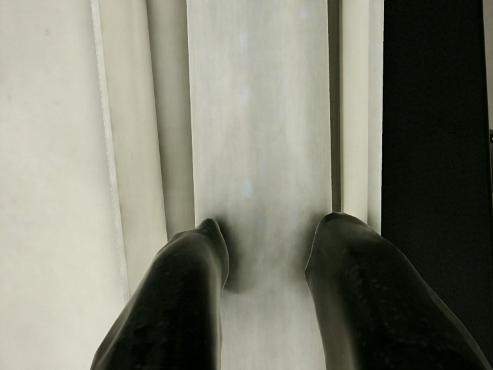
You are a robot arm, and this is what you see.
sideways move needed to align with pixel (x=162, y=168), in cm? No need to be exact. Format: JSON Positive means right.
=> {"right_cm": -3}
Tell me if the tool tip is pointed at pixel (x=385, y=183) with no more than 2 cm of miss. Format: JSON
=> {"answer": false}
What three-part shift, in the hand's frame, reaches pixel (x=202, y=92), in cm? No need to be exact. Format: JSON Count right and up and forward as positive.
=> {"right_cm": -1, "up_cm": 3, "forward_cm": 1}
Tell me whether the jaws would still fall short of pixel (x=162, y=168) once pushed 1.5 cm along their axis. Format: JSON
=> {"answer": true}
